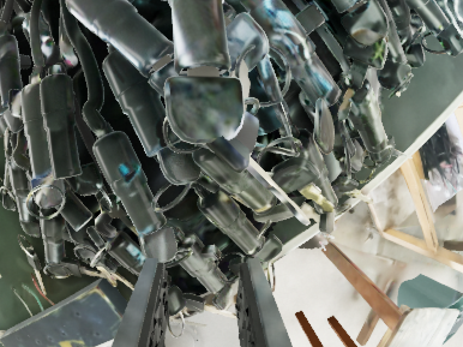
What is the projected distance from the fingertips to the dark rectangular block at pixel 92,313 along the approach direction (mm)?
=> 71mm
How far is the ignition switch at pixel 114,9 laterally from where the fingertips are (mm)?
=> left 36mm
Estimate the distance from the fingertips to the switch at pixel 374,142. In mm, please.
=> 138mm
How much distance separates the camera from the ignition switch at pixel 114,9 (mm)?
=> 87mm
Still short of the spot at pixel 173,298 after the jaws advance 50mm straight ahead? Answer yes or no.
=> yes
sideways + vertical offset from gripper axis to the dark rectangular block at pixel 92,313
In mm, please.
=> left 92mm and down 105mm
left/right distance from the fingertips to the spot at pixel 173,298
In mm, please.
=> left 23mm
